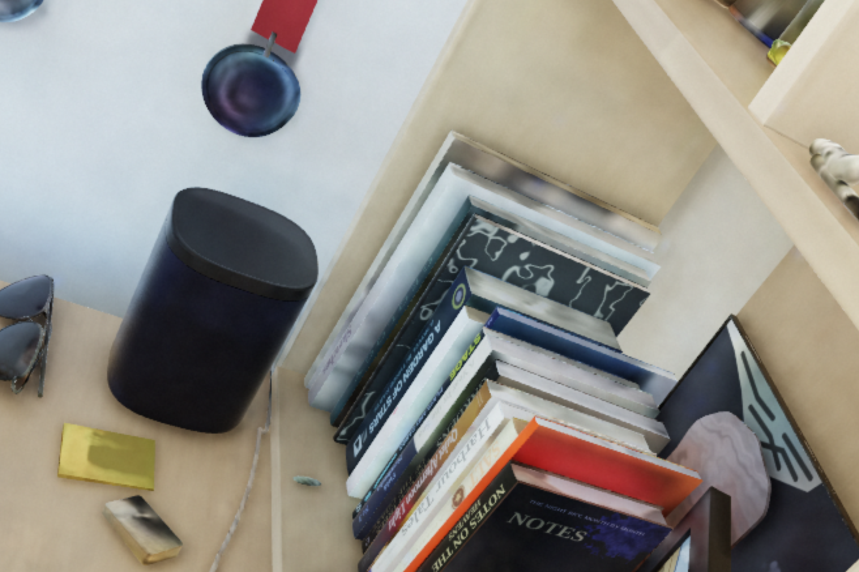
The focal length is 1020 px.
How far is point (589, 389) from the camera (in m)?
0.753
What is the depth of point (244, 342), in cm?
79.3
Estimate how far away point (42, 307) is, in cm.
82.6
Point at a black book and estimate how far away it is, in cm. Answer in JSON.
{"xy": [541, 533], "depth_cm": 67.3}
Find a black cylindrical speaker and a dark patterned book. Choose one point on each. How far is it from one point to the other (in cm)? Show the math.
Black cylindrical speaker: at (243, 311), depth: about 77.3 cm
Dark patterned book: at (610, 302), depth: about 84.4 cm
Difference in the image plane: about 28.8 cm
Depth difference = 84.4 - 77.3 = 7.1 cm
Straight-line distance = sqrt(difference in the image plane^2 + depth difference^2) = sqrt(28.8^2 + 7.1^2) = 29.7 cm
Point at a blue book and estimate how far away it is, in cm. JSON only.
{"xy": [559, 342], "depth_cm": 76.7}
